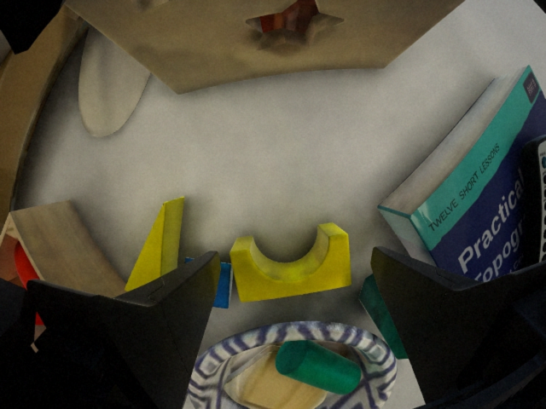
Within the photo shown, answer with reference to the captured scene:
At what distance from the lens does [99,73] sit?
121 mm

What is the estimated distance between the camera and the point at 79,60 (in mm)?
127

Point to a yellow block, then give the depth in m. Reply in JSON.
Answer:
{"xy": [325, 257], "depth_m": 0.118}

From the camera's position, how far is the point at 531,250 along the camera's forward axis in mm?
93

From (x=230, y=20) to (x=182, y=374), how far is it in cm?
12.6

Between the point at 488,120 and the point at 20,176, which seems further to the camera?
the point at 20,176

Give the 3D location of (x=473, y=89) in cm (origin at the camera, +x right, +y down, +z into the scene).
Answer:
(16.5, -9.5, 13.4)

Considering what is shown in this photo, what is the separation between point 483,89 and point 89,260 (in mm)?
337

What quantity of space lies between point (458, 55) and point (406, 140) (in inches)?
4.08

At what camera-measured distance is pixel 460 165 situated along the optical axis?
0.324 ft

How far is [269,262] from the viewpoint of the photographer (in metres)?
0.141

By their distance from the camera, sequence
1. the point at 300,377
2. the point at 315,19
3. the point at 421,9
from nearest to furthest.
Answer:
1. the point at 421,9
2. the point at 315,19
3. the point at 300,377

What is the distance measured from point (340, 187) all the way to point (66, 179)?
204 mm

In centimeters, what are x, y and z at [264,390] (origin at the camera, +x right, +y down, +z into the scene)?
(-0.6, 14.5, 14.9)

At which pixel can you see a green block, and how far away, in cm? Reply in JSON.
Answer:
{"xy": [317, 371], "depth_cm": 12.2}

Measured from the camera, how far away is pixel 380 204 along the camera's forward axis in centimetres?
14.1

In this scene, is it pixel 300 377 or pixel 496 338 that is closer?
pixel 496 338

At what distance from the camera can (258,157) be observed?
141 millimetres

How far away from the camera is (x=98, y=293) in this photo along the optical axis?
0.121 meters
